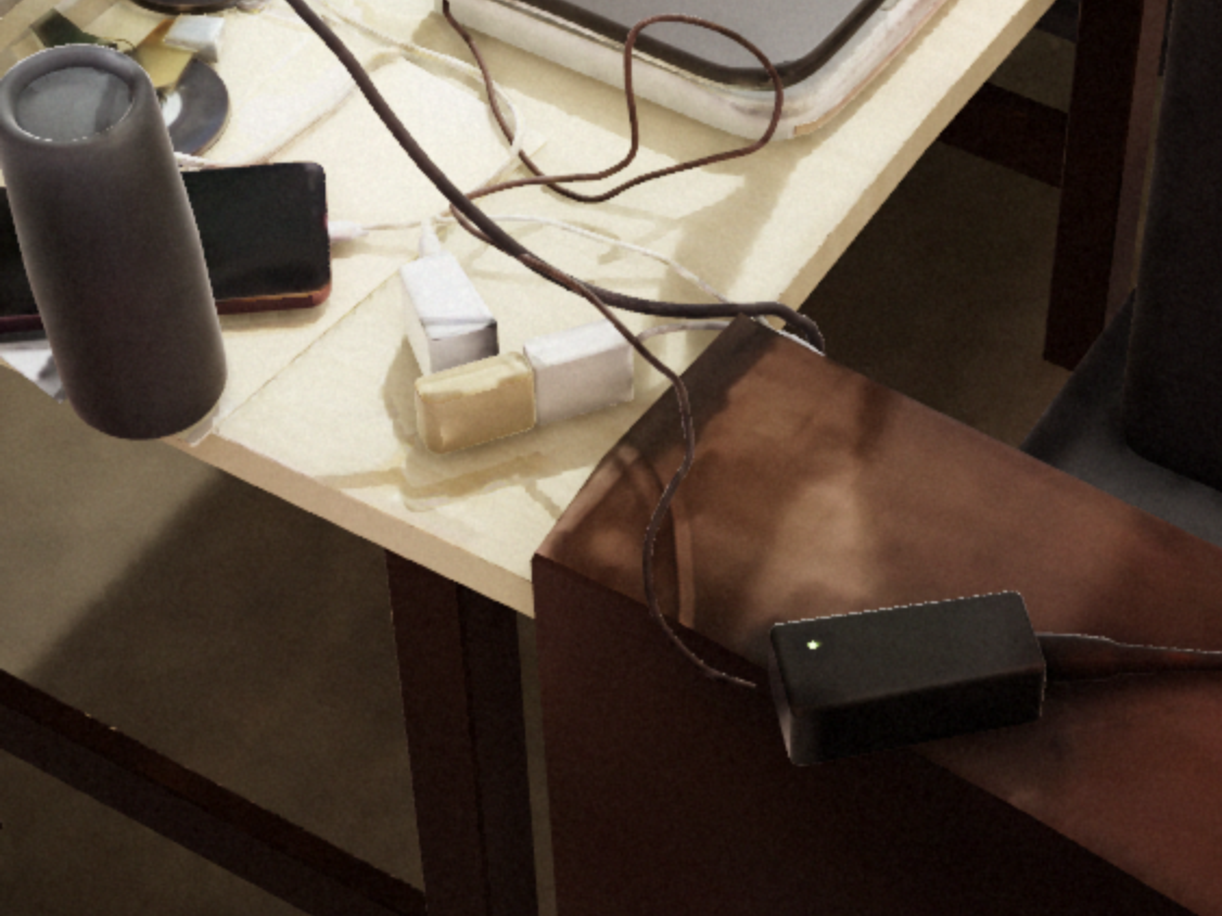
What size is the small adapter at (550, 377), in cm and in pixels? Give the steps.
Actual span ~ 9.0 cm
Edges: (416, 416), (631, 354)
Apparent span = sqrt((631 - 416)**2 + (416 - 354)**2) = 224 px
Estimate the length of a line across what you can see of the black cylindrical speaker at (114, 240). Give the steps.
Actual span ~ 6.7 cm
Edges: (24, 263), (194, 220)
Apparent span = sqrt((194 - 24)**2 + (263 - 220)**2) = 175 px
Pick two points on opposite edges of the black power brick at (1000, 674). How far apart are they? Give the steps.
Actual span ~ 4.8 cm
Edges: (986, 594), (1010, 726)
Apparent span = sqrt((1010 - 986)**2 + (726 - 594)**2) = 134 px
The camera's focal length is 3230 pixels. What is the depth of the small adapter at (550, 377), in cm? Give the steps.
Depth = focal length * actual span / apparent span = 3230 * 9.0 / 224 = 129.8 cm
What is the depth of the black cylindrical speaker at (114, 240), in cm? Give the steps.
Depth = focal length * actual span / apparent span = 3230 * 6.7 / 175 = 123.7 cm
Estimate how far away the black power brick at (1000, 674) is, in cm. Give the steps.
Depth = focal length * actual span / apparent span = 3230 * 4.8 / 134 = 115.7 cm
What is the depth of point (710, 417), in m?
1.269
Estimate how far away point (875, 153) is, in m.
1.425
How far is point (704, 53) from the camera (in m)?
1.416
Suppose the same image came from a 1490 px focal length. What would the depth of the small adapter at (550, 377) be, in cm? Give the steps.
Depth = focal length * actual span / apparent span = 1490 * 9.0 / 224 = 59.9 cm
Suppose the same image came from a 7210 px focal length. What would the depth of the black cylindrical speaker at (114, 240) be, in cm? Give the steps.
Depth = focal length * actual span / apparent span = 7210 * 6.7 / 175 = 276.0 cm
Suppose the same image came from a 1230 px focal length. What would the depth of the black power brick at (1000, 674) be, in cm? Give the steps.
Depth = focal length * actual span / apparent span = 1230 * 4.8 / 134 = 44.1 cm
